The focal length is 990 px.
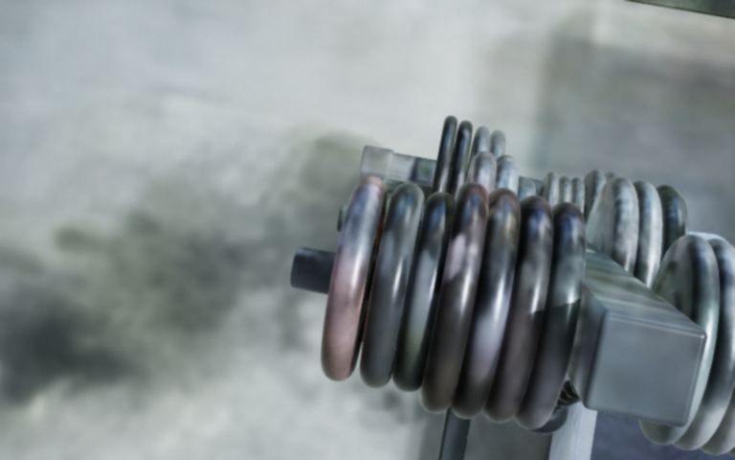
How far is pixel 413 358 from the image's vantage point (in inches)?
21.19

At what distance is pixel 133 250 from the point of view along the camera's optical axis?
1642mm

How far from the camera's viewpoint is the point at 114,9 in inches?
69.10

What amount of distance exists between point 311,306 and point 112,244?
0.346 metres

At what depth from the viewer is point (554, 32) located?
1.752 metres

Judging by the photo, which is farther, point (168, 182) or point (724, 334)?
point (168, 182)

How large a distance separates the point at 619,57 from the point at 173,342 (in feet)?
2.972

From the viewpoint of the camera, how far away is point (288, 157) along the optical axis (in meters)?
1.686

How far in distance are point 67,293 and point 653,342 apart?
1309 millimetres

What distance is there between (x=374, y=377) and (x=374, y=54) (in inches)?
49.06

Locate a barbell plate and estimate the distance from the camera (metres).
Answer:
(354, 276), 0.529 metres

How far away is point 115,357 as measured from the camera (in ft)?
5.234

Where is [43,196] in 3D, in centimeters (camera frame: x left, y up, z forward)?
(54.2, 5.5, 166.4)

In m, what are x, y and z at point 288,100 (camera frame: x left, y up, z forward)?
(0.136, 0.223, 1.714)

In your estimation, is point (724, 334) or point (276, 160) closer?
point (724, 334)

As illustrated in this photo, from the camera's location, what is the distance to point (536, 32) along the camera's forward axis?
1752 millimetres

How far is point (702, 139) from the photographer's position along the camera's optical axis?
5.584 ft

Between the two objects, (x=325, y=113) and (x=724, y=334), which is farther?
(x=325, y=113)
